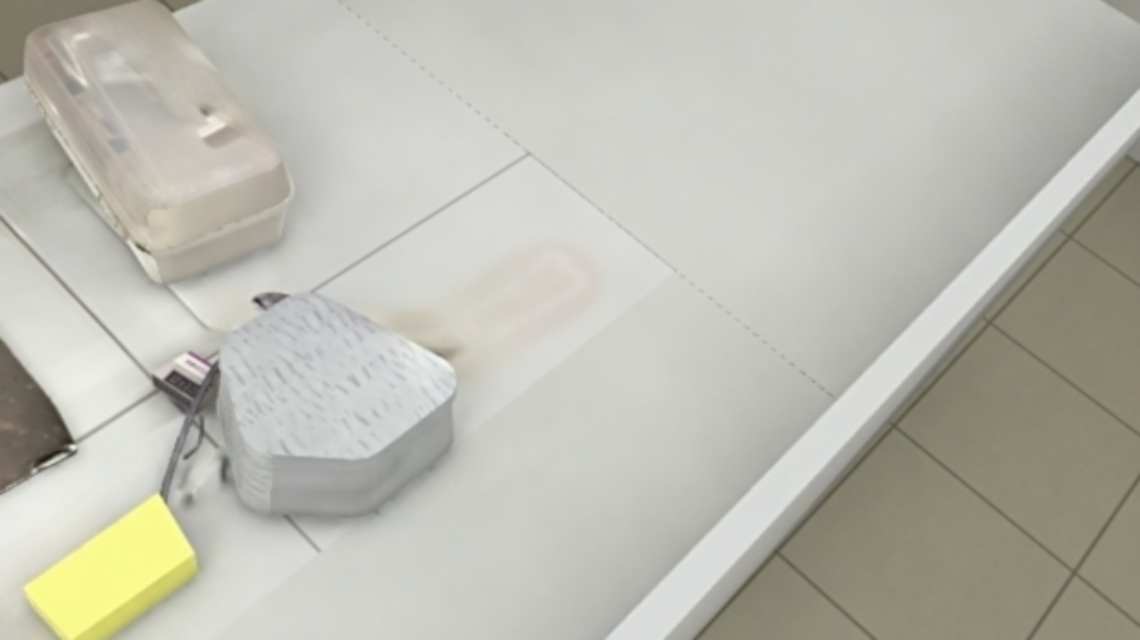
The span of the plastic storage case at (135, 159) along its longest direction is 28.3cm.
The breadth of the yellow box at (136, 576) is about 7.0cm.
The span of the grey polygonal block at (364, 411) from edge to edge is 19.9cm.
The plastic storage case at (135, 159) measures 16.0cm across.
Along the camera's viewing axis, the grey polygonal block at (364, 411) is 84.8cm out.
